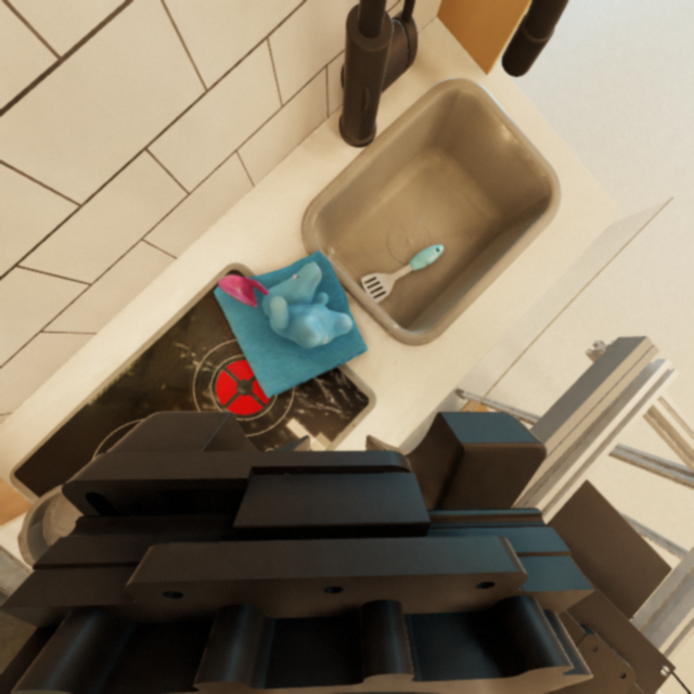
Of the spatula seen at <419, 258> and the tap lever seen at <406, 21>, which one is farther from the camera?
The spatula

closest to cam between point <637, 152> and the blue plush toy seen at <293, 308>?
The blue plush toy seen at <293, 308>

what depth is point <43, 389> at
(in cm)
18.4 cm

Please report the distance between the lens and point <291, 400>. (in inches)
7.7 in

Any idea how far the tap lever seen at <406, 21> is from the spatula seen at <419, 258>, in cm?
17.7 cm

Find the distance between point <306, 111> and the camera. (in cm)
17.8 cm

